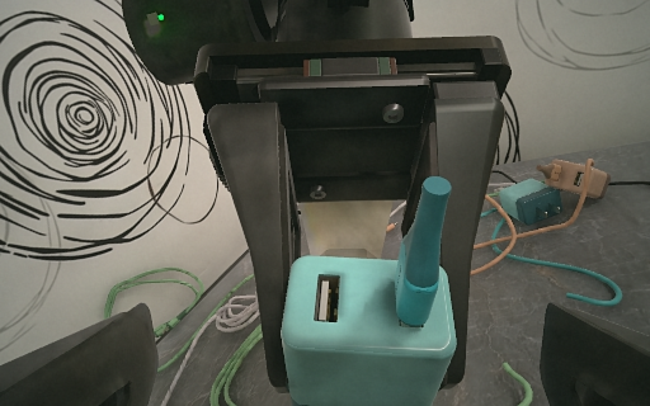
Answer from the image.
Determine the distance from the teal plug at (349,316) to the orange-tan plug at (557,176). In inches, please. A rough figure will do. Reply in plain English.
roughly 15 inches
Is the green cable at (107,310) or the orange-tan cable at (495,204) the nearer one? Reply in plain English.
The orange-tan cable is closest.
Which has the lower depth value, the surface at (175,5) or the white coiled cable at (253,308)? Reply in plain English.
It looks like the surface at (175,5) is nearer.
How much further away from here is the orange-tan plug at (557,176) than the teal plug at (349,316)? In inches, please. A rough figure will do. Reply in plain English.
13 inches farther.
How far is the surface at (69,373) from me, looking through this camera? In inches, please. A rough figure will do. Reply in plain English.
Somewhere near 2 inches.
